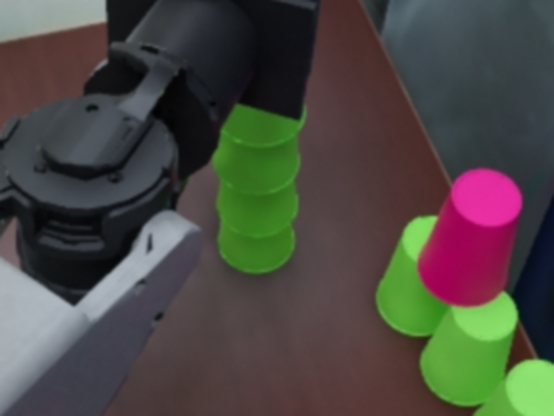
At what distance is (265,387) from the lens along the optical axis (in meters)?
0.705

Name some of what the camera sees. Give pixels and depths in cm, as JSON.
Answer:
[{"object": "green cup", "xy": [273, 247], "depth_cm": 73.8}]

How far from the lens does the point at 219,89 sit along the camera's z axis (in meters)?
0.425

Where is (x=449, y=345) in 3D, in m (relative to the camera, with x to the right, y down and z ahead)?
(0.114, 0.091, 0.663)

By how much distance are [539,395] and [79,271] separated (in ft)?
1.153

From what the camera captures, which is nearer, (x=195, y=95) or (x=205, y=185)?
(x=195, y=95)

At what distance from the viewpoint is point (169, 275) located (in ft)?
1.210

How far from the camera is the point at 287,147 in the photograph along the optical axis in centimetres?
64.8

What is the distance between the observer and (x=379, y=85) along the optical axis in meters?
0.869

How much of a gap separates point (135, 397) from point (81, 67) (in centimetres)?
31.9

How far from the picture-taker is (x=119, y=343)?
1.183ft

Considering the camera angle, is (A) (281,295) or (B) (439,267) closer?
(B) (439,267)

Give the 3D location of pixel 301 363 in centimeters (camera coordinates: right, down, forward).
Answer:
(1.7, 11.2, 71.6)

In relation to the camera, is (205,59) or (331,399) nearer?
(205,59)

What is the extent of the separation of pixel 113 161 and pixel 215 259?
41.1 cm

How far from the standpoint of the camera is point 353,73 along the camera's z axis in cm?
87.6

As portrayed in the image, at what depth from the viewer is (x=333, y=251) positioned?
77.1 cm
